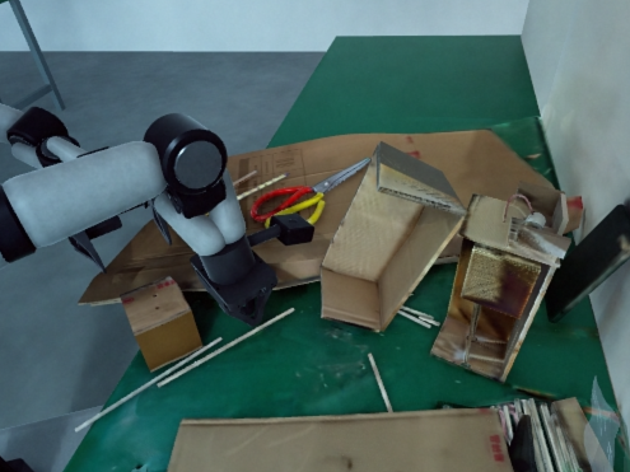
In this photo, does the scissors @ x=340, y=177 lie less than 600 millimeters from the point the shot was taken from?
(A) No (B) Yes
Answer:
(A) No
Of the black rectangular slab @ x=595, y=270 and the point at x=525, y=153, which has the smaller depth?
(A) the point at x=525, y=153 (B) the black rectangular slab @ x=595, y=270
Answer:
(B) the black rectangular slab @ x=595, y=270
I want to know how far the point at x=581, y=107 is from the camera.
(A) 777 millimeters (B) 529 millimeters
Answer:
(A) 777 millimeters
